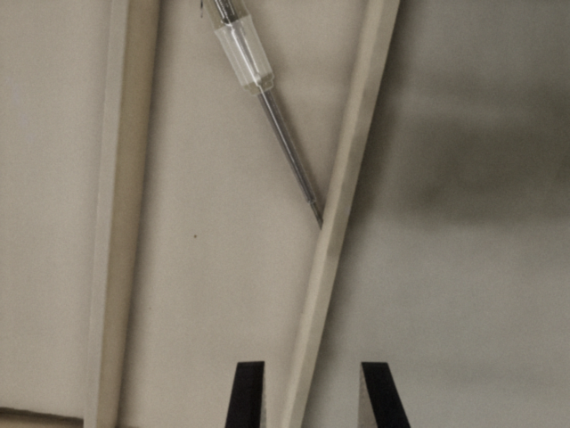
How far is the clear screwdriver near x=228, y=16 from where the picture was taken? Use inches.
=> Approximately 7.6 in
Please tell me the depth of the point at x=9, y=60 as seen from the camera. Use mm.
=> Approximately 211 mm
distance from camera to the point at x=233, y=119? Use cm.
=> Approximately 21.9 cm
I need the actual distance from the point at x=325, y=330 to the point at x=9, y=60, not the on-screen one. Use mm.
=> Approximately 176 mm
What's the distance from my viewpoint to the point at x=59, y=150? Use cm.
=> Approximately 22.2 cm
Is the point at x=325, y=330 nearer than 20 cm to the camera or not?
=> No
